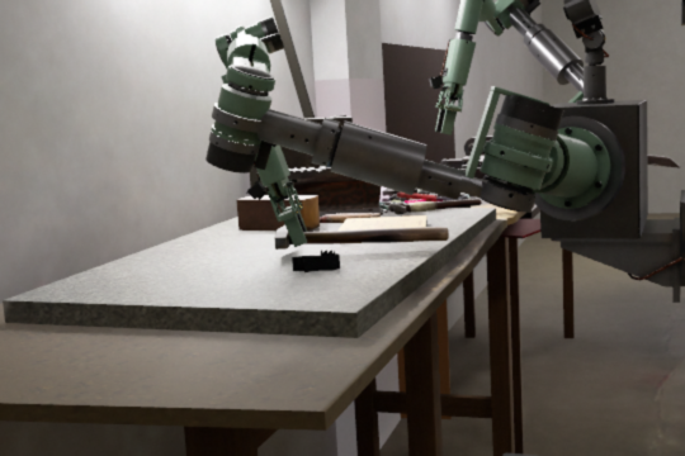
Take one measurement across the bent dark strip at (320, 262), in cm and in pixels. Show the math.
Physical size ≈ 5.6 cm
Edge pixels: (304, 264), (339, 260)
Size in pixels = √((339 - 304)² + (264 - 260)²) = 35 px
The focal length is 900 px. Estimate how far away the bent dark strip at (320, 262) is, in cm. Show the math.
Distance = focal length × physical size / size in pixels = 900 × 5.6 / 35 = 144.0 cm
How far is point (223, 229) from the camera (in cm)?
191.3
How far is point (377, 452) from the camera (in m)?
2.902
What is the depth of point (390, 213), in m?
2.045
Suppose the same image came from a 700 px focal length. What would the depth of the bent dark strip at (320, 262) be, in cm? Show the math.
Distance = focal length × physical size / size in pixels = 700 × 5.6 / 35 = 112.0 cm
